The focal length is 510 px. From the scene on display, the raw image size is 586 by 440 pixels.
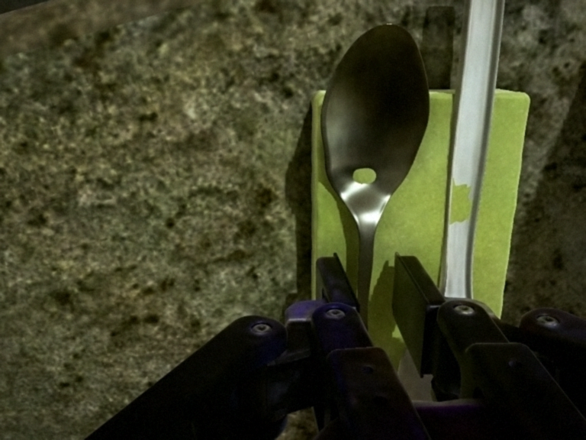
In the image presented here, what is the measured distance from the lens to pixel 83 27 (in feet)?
0.550

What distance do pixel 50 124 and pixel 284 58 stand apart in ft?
0.274

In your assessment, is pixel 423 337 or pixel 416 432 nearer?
pixel 416 432

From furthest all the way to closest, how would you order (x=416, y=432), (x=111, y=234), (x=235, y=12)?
(x=111, y=234), (x=235, y=12), (x=416, y=432)

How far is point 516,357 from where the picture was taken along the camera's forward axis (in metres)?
0.099

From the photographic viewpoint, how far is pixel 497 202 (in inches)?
6.78

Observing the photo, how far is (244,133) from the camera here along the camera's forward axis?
181mm

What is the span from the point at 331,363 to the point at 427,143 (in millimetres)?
91

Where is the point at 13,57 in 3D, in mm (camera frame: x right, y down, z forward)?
(-92, -54, 169)

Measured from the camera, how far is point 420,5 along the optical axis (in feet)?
0.562

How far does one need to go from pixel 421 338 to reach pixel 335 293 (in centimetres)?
2.6

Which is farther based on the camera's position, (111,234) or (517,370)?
(111,234)

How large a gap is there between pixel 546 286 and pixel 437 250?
6.3 centimetres

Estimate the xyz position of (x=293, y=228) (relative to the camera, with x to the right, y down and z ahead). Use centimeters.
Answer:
(0.0, 0.3, 19.4)

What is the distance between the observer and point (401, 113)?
154mm

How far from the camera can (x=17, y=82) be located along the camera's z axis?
17.2 centimetres

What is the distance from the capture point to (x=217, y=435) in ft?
0.331
